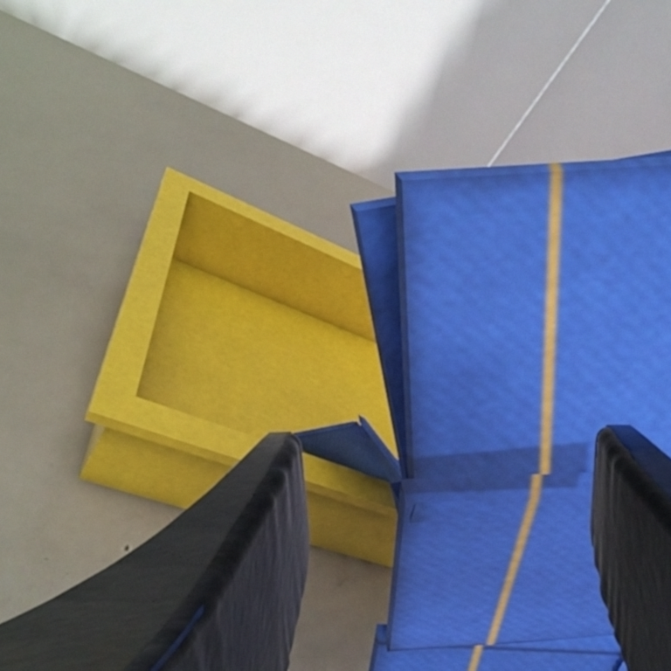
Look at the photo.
nearest to the jaws — the point at x=3, y=518 or the point at x=638, y=424?
Answer:
The point at x=638, y=424
Work out how the tool tip must move in its own frame to touch the point at x=34, y=564.
Answer:
Left by 21.6 centimeters, down by 21.6 centimeters and forward by 24.1 centimeters
